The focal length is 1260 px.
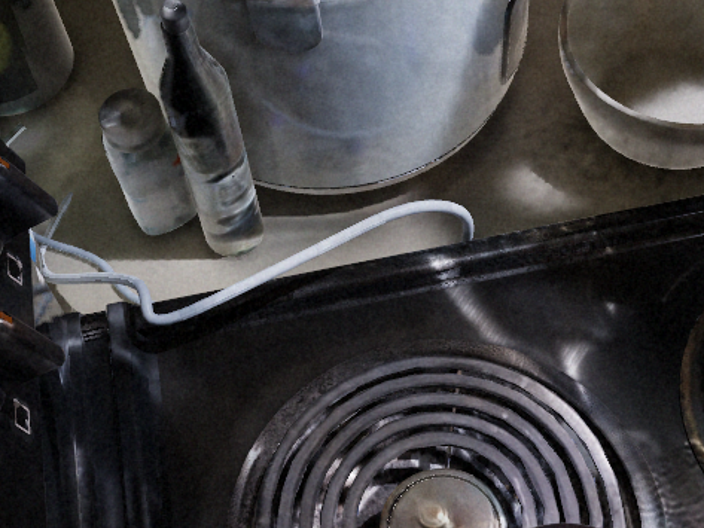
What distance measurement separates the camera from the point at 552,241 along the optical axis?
2.389 ft

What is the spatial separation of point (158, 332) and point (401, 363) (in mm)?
143

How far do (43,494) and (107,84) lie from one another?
1.422 ft

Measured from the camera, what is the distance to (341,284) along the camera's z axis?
724mm

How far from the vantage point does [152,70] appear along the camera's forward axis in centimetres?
75.5

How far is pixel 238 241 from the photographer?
2.570 feet

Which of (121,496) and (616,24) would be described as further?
(616,24)

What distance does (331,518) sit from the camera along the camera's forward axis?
2.121ft

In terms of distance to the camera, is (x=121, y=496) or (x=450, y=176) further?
(x=450, y=176)

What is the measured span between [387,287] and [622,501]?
17.7 centimetres

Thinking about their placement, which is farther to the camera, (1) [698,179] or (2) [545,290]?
(1) [698,179]

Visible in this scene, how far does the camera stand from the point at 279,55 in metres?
0.672

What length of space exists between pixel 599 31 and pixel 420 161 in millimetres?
156

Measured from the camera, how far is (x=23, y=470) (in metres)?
0.500

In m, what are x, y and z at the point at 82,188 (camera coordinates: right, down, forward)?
(-0.180, -0.051, 0.837)

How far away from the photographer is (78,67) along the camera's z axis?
0.890m

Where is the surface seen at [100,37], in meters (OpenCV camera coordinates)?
(-0.181, -0.163, 0.903)
